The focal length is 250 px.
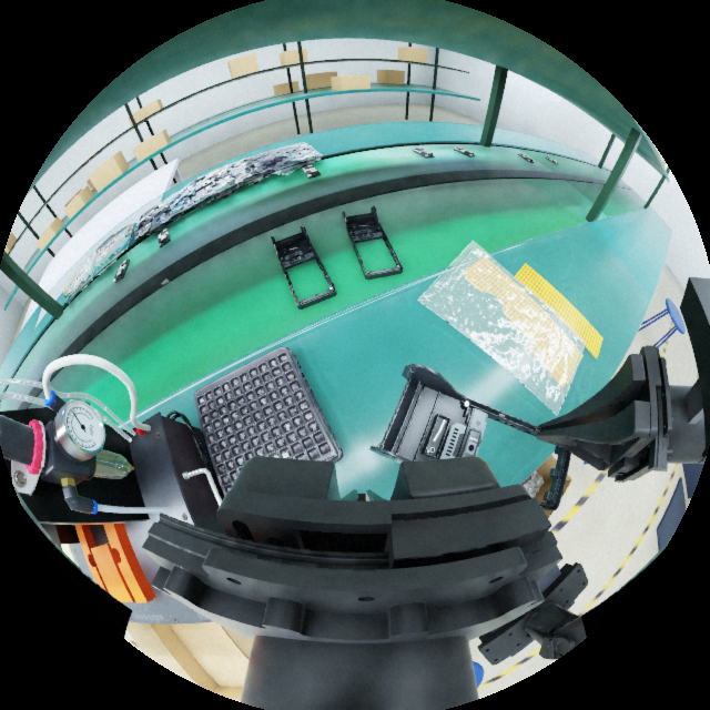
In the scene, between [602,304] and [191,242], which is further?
[191,242]

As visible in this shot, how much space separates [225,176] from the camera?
61.1 centimetres

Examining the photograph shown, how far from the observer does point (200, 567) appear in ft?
0.087

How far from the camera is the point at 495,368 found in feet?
1.096

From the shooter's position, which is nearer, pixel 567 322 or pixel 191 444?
pixel 191 444

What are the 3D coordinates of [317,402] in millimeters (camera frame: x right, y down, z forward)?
(-49, 62, 326)

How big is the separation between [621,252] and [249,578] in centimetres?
114.8

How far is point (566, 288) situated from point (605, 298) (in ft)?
0.511

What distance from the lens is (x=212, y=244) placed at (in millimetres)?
493

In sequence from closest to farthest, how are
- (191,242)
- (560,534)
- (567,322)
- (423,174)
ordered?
(567,322), (191,242), (423,174), (560,534)

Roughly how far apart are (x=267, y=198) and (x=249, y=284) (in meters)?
0.333

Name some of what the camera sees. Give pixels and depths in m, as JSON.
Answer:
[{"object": "black component tray", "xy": [237, 426], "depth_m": 0.281}, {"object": "loose yellow sheet", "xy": [572, 316], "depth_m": 0.366}, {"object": "clear bag", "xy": [474, 294], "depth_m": 0.386}]

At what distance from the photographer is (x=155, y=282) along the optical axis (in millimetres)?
459

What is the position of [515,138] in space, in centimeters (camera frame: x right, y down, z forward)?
(102.2, -138.3, 94.3)

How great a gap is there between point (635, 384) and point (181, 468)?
0.392 meters

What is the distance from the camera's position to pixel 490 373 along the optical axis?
1.088 feet

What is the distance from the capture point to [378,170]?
0.618 meters

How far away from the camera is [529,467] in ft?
0.885
